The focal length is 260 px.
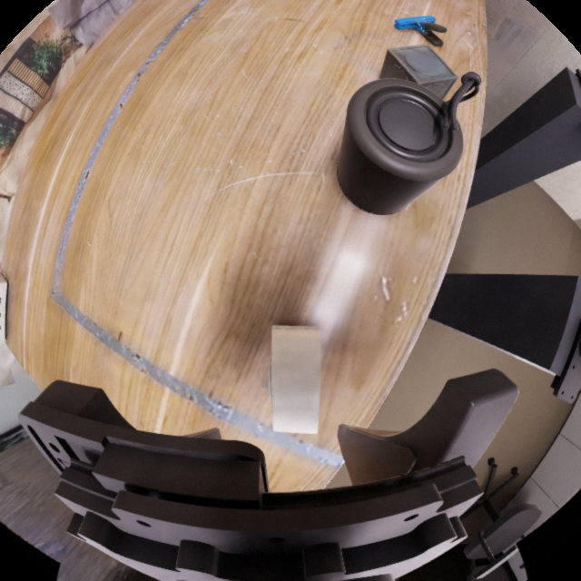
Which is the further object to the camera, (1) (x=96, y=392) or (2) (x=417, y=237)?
(2) (x=417, y=237)

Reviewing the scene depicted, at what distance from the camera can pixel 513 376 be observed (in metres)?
1.01

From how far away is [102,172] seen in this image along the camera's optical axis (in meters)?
0.26

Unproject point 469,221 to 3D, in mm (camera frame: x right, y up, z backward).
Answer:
(862, 334, -1002)

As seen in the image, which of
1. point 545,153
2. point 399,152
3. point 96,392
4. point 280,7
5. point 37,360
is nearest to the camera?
point 96,392

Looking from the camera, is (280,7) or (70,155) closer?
(280,7)

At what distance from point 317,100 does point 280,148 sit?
7.3cm

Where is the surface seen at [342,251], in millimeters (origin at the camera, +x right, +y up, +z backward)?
(48, 36, -231)

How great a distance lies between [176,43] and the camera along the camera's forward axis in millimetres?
233

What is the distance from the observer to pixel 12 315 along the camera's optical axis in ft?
0.99

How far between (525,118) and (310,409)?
31.12 inches

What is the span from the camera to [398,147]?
126 millimetres

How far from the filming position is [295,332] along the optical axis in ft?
0.67

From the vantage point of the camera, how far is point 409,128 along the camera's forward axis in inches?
4.92

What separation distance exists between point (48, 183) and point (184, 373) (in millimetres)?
397

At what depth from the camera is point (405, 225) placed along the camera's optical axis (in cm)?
22.3

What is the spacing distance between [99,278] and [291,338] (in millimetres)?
258
